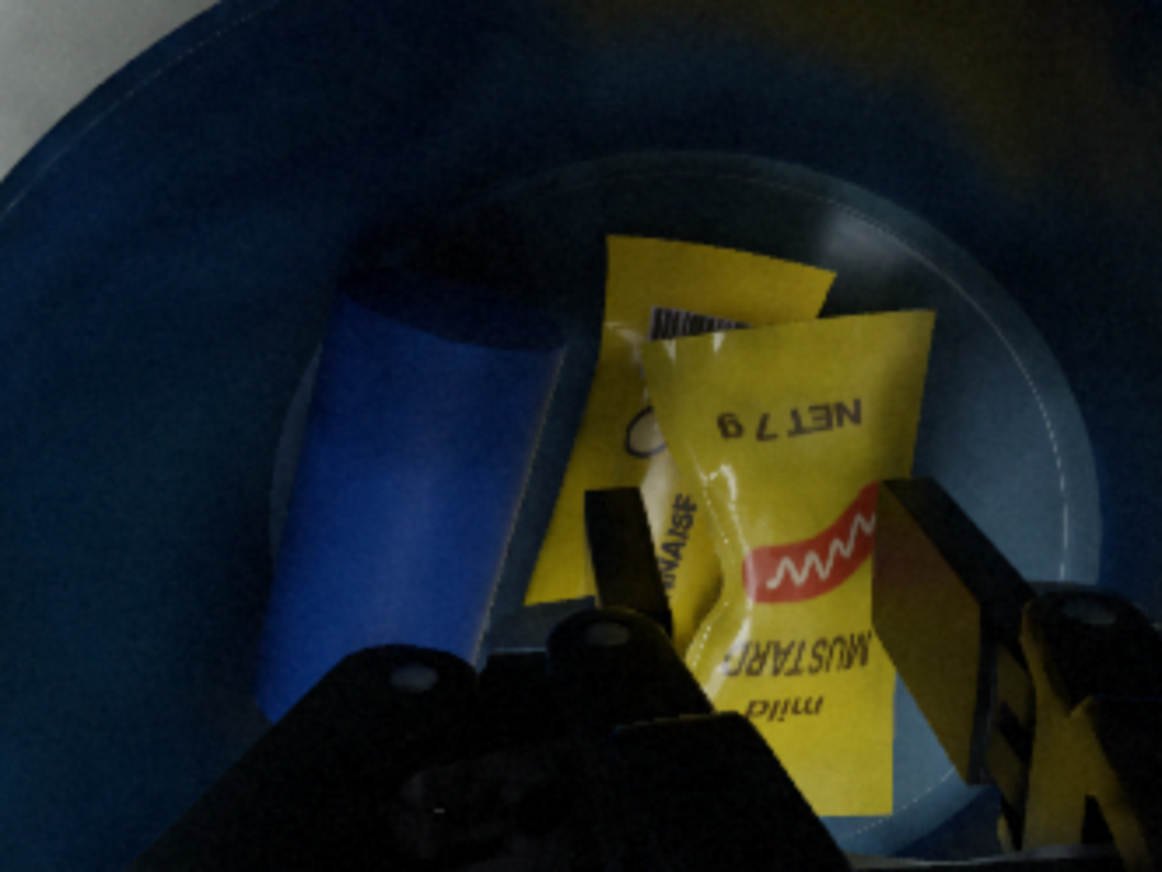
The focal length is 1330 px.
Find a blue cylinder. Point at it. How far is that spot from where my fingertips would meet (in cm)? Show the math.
Where the fingertips would meet: at (754, 555), depth ~ 17.2 cm
Blue cylinder: at (449, 404), depth ~ 15.6 cm
Ahead = object depth - fingertip depth = 15.6 - 17.2 = -1.6 cm
Right of the fingertips ~ -3.9 cm
Down from the fingertips ~ -1.9 cm
Total distance = sqrt(ahead**2 + right**2 + down**2) = sqrt((-1.6)**2 + (-3.9)**2 + (-1.9)**2) = 4.6 cm
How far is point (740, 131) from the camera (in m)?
0.160
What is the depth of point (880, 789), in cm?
19.6
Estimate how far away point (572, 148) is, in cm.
16.6
